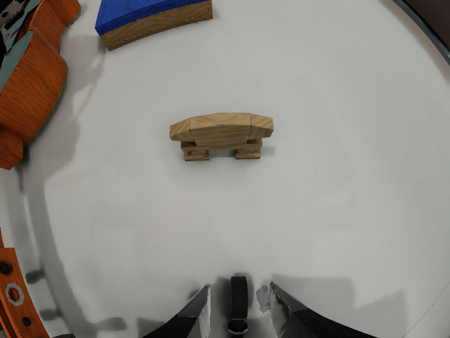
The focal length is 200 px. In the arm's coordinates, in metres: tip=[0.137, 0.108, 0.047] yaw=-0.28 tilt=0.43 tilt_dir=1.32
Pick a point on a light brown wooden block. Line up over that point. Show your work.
Light brown wooden block: pixel (199, 131)
Where the gripper would land: (238, 280)
Error right in the picture ≈ -0.018 m
Error up in the picture ≈ 0.074 m
Picture right, in the arm's axes = (cos(yaw), sin(yaw)) = (cos(-0.28), sin(-0.28)) = (0.961, -0.276)
Picture up, in the arm's axes = (-sin(yaw), cos(yaw)) = (0.276, 0.961)
Move = error right * picture right + error up * picture up = -0.018 * (0.961, -0.276) + 0.074 * (0.276, 0.961) = (0.003, 0.076) m
Target = tip + move = (0.137, 0.108) + (0.003, 0.076) = (0.140, 0.184) m
Length of the move = sqrt(0.003^2 + 0.076^2) = 0.076 m
Lined up already (within 0.02 m)? 0.076 >= 0.02, so no
